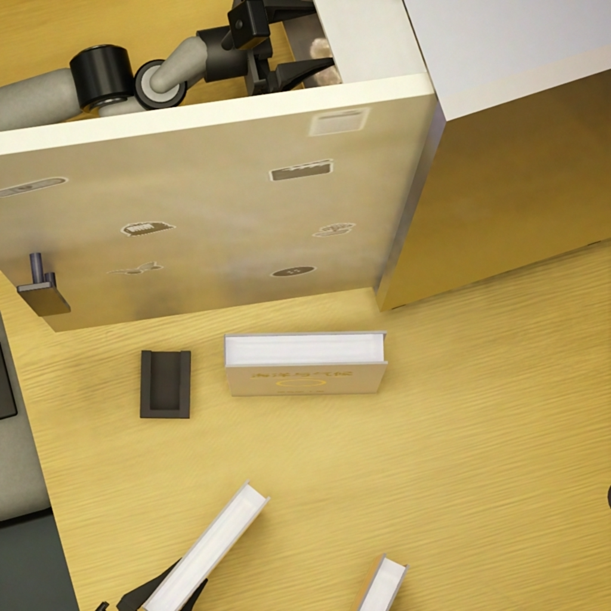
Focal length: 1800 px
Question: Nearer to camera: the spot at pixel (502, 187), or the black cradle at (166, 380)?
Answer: The spot at pixel (502, 187)

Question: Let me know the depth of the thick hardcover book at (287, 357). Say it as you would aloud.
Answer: One hundred eighty-five centimetres

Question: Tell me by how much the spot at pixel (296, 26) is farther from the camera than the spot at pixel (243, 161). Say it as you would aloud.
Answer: Seventy-one centimetres

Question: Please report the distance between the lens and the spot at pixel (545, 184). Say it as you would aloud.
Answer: One hundred fifty-three centimetres

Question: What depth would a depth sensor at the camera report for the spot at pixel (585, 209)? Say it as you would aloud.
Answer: One hundred seventy-four centimetres

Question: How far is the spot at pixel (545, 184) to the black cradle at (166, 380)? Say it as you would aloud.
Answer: Sixty-nine centimetres

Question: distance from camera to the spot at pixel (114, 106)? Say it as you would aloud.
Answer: One hundred ninety-one centimetres

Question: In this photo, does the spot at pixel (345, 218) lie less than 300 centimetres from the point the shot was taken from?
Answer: Yes

